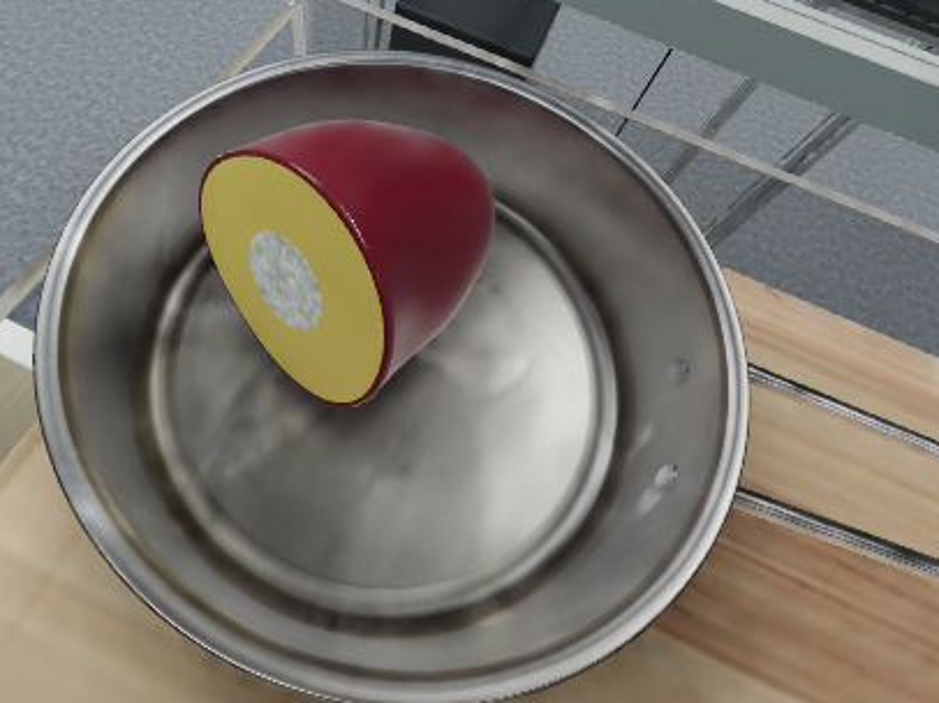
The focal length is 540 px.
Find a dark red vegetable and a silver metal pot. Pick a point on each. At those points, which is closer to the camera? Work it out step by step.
Dark red vegetable: at (331, 223), depth ≈ 6.7 cm
Silver metal pot: at (602, 502), depth ≈ 9.0 cm
Compare the depths: 6.7 < 9.0
Closer to the camera: dark red vegetable
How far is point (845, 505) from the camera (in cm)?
10.2
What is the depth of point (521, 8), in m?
0.601
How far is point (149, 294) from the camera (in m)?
0.095
